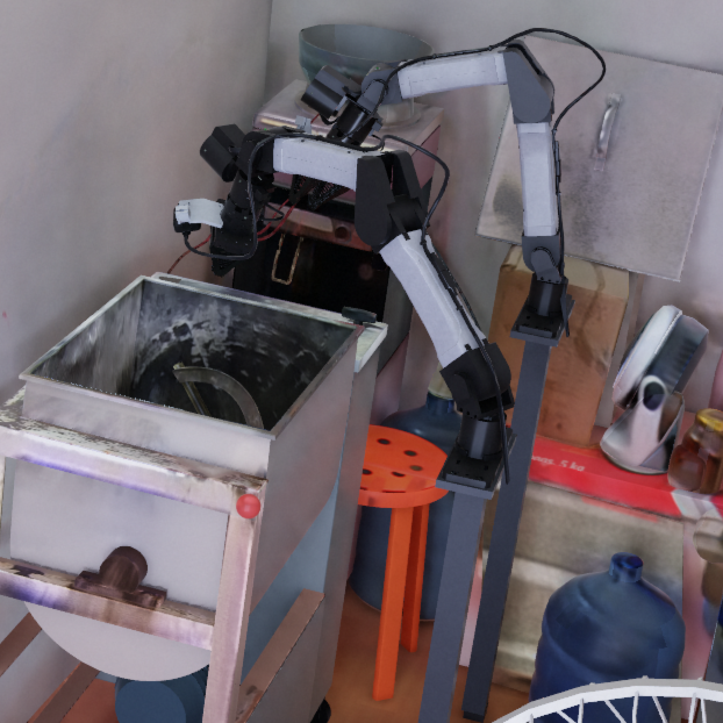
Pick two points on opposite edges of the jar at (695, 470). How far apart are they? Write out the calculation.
Real span ≈ 10.8 cm
Endpoints: (690, 491), (705, 433)
Span in pixels = √((705 − 690)² + (491 − 433)²) = 60 px
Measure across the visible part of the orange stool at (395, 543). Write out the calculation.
Real span ≈ 49.2 cm
Endpoints: (373, 699), (412, 433)
Span in pixels = √((412 − 373)² + (699 − 433)²) = 269 px
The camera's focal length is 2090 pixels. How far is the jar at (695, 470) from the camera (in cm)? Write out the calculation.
Depth = focal length × real span ÷ span in pixels = 2090 × 10.8 ÷ 60 = 376.2 cm
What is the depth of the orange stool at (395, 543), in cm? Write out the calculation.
Depth = focal length × real span ÷ span in pixels = 2090 × 49.2 ÷ 269 = 382.3 cm
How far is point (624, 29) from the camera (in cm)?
392.3
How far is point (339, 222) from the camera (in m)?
3.91
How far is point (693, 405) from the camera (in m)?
4.11
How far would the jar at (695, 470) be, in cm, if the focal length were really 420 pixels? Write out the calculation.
Depth = focal length × real span ÷ span in pixels = 420 × 10.8 ÷ 60 = 75.6 cm
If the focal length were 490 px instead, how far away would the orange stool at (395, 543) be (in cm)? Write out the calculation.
Depth = focal length × real span ÷ span in pixels = 490 × 49.2 ÷ 269 = 89.6 cm
